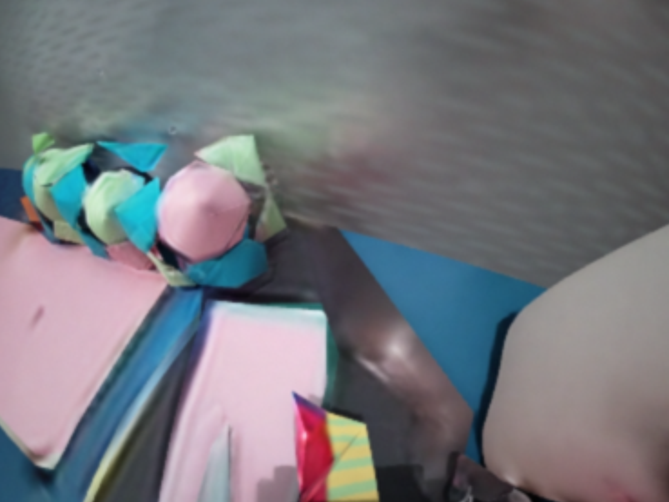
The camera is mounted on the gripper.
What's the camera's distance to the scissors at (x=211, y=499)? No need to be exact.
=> Estimated at 15 centimeters.
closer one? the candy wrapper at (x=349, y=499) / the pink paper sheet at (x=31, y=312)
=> The nearer one is the candy wrapper.
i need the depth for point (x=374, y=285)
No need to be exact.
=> Roughly 25 centimeters.
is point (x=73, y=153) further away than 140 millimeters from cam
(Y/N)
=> Y.
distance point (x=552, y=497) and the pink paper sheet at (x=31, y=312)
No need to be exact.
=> Close to 43 centimeters.
